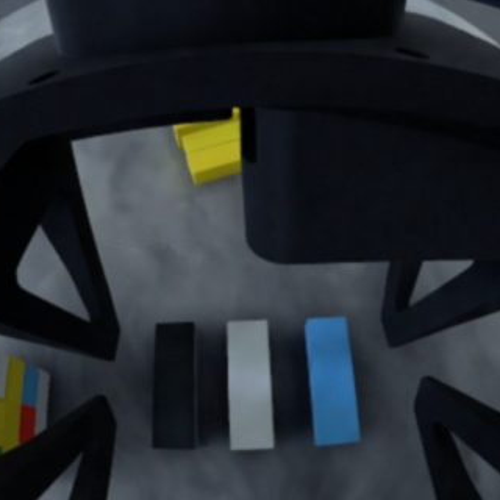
Q1. Width of the blue block at x=332, y=338 greater than 2 in? (Y/N)
A1. N.

